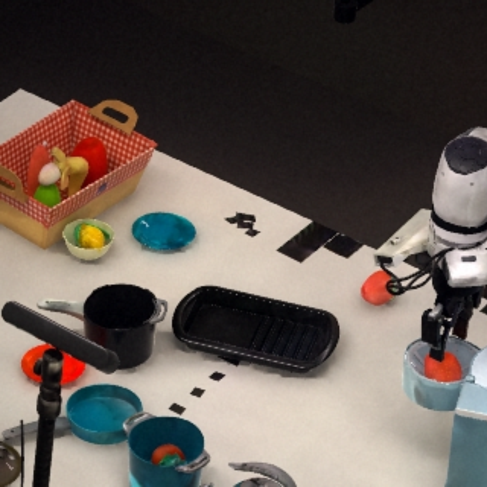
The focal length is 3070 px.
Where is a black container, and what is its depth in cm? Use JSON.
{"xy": [125, 324], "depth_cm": 478.0}
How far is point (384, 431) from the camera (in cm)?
464.6
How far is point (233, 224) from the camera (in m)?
5.034
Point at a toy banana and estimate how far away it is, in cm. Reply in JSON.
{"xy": [60, 168], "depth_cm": 492.9}
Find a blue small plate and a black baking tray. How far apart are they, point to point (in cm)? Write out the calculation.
Blue small plate: at (180, 235), depth ≈ 499.1 cm
Black baking tray: at (303, 329), depth ≈ 482.5 cm
Gap in the image plane ≈ 25.3 cm
Depth gap = 499.1 - 482.5 = 16.6 cm
Distance = sqrt(gap in the image plane^2 + depth gap^2) = sqrt(25.3^2 + 16.6^2) = 30.3 cm
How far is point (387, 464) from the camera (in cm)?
458.4
